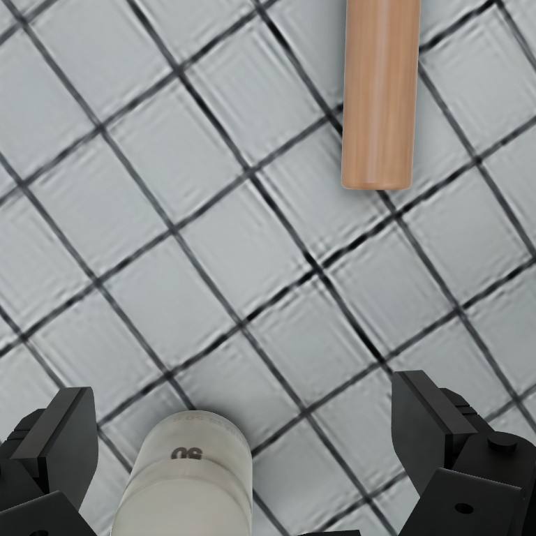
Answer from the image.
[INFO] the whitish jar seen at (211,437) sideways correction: left 1.2cm
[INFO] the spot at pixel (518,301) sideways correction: right 11.5cm
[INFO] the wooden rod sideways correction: right 5.3cm
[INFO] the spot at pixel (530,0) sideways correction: right 11.2cm
